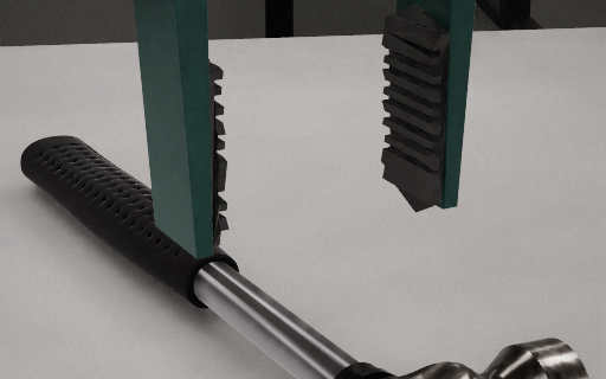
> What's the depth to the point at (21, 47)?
about 71.1 centimetres
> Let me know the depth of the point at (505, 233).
about 49.5 centimetres
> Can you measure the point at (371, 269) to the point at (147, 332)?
about 7.7 centimetres
